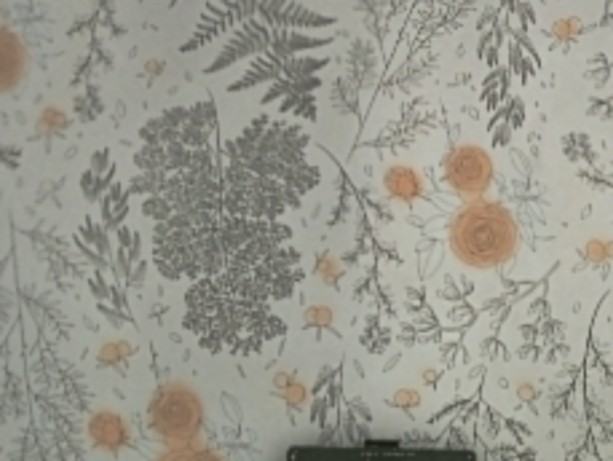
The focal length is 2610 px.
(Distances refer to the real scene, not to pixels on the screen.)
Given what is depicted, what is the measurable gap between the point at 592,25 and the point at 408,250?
0.178 metres

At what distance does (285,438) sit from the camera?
147.5 centimetres

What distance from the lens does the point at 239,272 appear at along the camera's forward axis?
4.938 feet

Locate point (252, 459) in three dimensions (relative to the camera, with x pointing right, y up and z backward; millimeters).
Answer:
(-30, -129, -1472)

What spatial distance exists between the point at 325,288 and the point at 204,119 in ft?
0.409

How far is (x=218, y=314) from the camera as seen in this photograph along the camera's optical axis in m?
1.498

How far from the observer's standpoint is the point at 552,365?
4.868 ft

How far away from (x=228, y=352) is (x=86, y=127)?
0.160 meters

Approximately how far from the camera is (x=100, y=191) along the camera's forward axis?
1522mm

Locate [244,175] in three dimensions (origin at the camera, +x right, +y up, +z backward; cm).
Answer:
(-3.6, 3.2, -152.3)

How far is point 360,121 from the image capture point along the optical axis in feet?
5.022

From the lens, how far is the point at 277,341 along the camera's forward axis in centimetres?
149.2

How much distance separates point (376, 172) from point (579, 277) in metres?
0.133

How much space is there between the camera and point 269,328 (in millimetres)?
1495

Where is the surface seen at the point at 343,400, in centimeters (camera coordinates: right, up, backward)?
(2.1, -9.6, -148.1)

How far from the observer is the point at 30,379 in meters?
1.489
